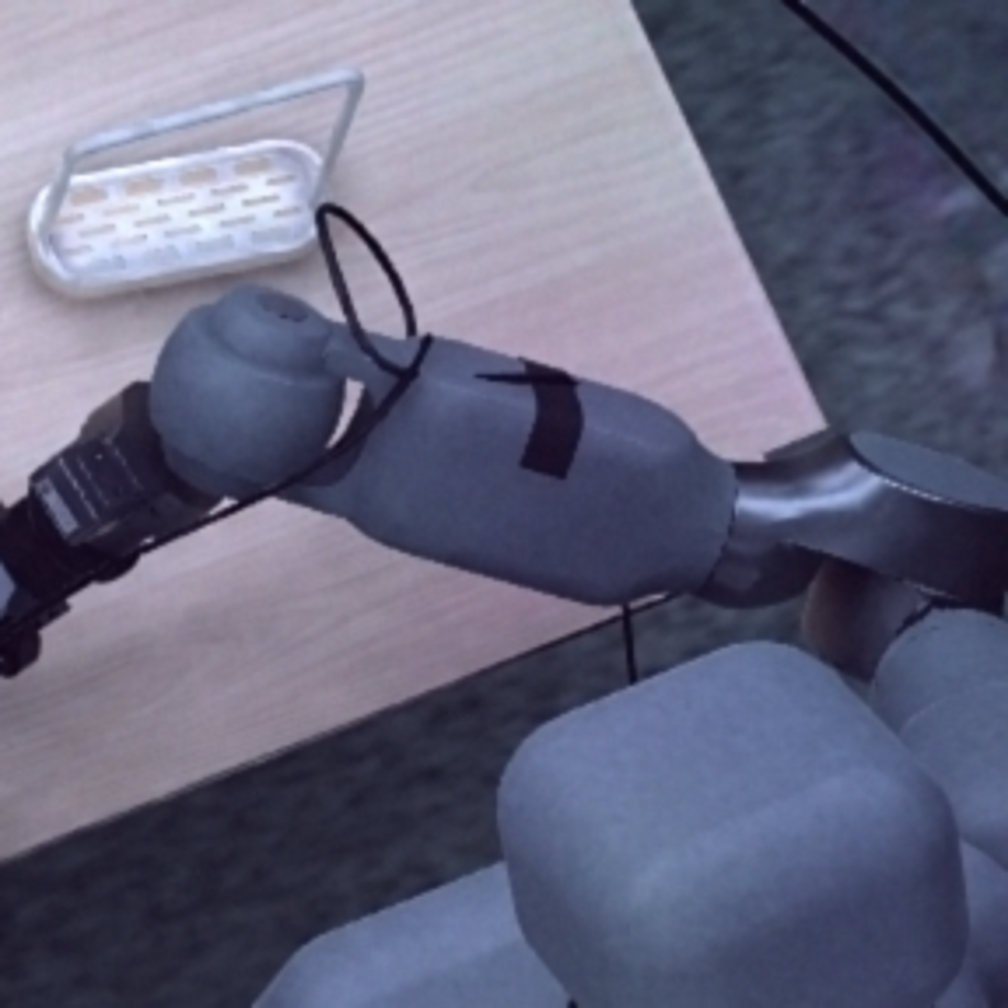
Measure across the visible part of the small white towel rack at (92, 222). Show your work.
Physical size ≈ 17.4 cm
Edge pixels: (28, 242), (339, 158)
Size in pixels = √((339 − 28)² + (242 − 158)²) = 322 px
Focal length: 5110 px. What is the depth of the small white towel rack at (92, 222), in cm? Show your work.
Depth = focal length × physical size / size in pixels = 5110 × 17.4 / 322 = 276.1 cm
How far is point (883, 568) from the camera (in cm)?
253.3
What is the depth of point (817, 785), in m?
1.90
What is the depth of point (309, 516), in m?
2.76
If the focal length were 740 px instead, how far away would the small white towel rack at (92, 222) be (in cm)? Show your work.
Depth = focal length × physical size / size in pixels = 740 × 17.4 / 322 = 40.0 cm
